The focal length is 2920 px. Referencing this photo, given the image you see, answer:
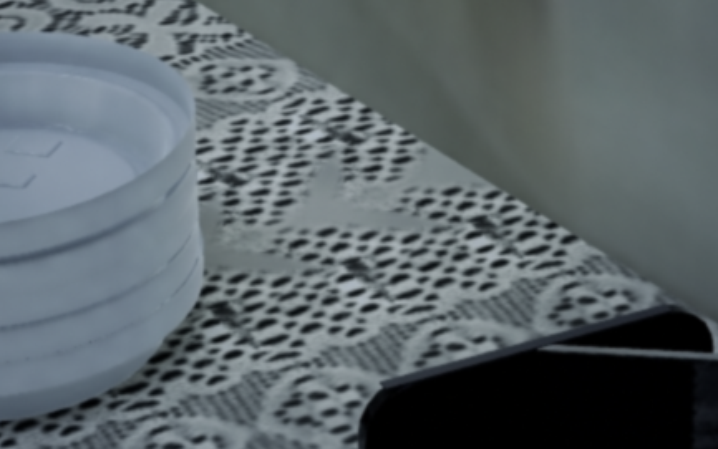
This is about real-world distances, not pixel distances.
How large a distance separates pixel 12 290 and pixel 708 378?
21.9 cm

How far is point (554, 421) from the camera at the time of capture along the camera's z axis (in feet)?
1.181

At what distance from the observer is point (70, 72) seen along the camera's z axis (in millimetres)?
575

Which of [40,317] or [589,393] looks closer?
[589,393]

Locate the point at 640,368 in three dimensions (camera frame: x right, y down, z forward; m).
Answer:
(0.032, 0.016, 0.334)

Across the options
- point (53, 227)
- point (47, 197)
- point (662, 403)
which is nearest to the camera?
point (662, 403)

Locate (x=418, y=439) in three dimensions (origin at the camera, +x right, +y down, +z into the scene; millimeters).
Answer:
(7, 26, 358)

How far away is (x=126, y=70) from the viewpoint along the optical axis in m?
0.572

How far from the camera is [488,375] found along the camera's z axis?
359 millimetres

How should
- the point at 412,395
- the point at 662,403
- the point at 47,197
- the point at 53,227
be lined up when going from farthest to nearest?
the point at 47,197 → the point at 53,227 → the point at 412,395 → the point at 662,403

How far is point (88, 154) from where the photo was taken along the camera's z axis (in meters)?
0.563

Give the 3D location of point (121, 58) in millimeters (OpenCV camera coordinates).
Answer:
(-46, -32, 572)

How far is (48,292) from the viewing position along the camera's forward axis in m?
0.517

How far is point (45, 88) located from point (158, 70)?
2.7 centimetres

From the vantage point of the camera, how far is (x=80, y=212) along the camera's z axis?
1.684 feet

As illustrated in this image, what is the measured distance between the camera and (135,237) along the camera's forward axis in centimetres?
52.4

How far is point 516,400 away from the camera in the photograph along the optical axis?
0.362 m

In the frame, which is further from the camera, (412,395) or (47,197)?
(47,197)

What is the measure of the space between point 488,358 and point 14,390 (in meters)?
0.183

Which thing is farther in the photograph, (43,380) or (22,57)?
(22,57)

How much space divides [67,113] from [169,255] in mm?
54

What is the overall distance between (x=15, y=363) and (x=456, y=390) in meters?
0.179
